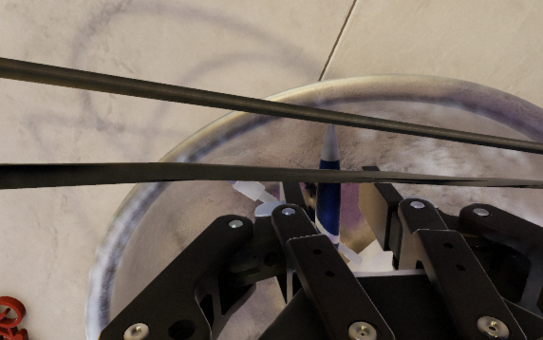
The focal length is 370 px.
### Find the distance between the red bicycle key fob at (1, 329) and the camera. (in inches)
Around 8.8 inches.

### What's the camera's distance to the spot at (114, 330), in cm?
Around 7.9 centimetres.

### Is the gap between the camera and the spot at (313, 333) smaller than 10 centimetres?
Yes.

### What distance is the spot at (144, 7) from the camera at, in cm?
Around 15.8 centimetres.

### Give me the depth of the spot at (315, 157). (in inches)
Around 7.2 inches.

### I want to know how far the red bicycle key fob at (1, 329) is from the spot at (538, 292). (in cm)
Around 27.7 centimetres.

